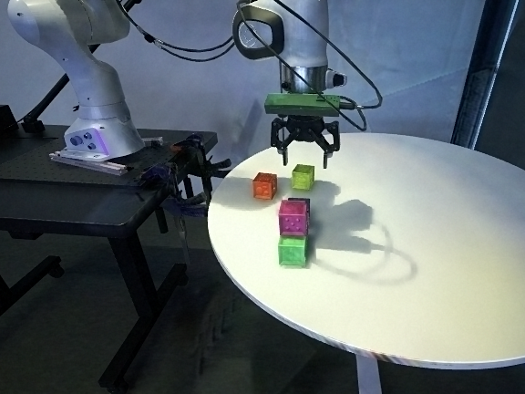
Quick one: is the pink building block at (x=295, y=224) under 100 mm wide? Reply YES or NO.

YES

To pick up the green building block at (x=293, y=245), how wide is it across?

56 mm

Work out how far the red-orange building block at (x=267, y=181) is from the green building block at (x=293, y=245).

278 mm

